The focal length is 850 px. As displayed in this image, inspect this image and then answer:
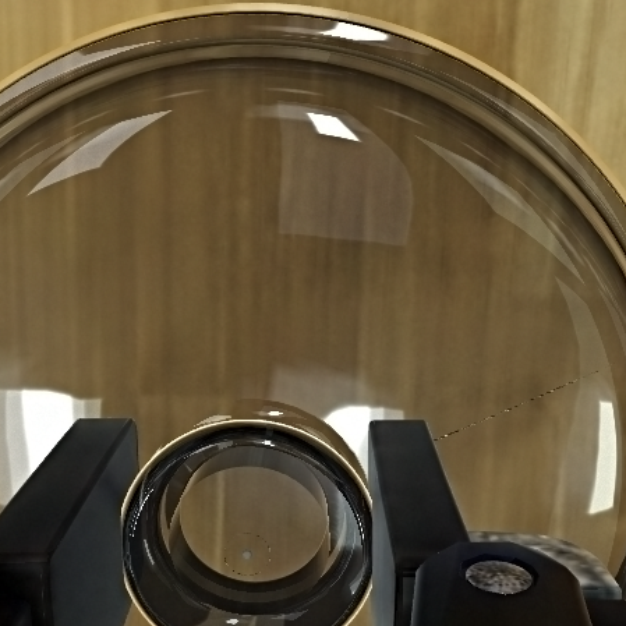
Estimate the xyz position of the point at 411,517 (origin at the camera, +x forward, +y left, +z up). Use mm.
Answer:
(77, -9, -19)

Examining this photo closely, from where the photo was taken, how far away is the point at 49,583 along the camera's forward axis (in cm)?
7.1

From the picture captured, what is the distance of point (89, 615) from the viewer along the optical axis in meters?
0.08

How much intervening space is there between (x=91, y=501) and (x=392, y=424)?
0.04 meters

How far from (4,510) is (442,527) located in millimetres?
40

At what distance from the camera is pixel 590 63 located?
16.0cm

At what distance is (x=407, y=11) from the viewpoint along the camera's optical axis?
0.520 feet

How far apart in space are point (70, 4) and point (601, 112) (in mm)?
102

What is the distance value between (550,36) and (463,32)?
0.02 m

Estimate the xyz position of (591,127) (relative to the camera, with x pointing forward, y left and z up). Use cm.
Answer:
(16.2, -5.3, 3.5)

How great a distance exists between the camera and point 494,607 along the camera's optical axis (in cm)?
5.6

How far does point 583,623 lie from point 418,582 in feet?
0.04

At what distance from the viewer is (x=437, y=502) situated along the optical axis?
80mm

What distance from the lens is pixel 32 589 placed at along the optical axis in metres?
0.07

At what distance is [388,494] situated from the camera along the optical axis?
0.269 ft

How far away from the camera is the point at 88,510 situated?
8.3 centimetres

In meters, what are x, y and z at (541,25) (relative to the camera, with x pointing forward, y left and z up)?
(0.158, -0.043, 0.054)
